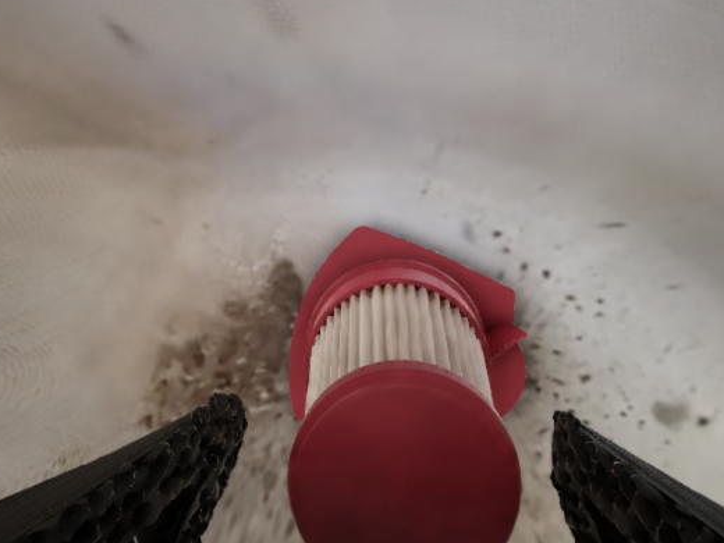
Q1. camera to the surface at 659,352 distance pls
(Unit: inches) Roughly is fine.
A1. about 6 inches

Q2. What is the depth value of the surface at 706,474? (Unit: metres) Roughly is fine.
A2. about 0.15 metres

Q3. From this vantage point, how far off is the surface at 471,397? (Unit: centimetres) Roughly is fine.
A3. about 6 centimetres

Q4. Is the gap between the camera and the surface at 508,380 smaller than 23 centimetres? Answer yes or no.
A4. yes

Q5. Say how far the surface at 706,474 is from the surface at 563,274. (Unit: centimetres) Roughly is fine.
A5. about 12 centimetres

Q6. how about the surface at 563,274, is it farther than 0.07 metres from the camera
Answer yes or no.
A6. yes

